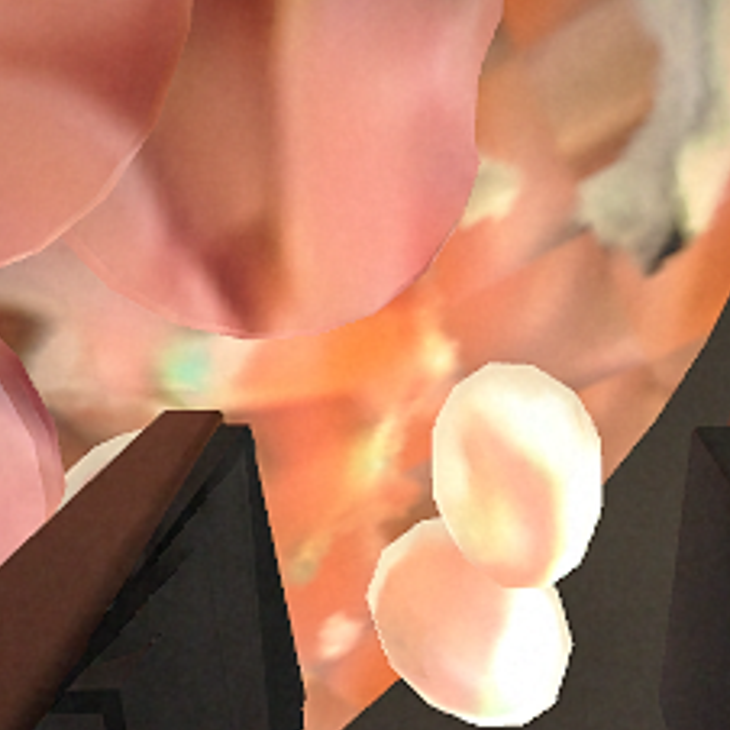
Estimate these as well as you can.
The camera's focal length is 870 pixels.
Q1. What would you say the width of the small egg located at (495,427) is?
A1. My estimate is 18 mm.

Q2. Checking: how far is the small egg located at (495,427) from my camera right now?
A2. Approximately 91 mm.

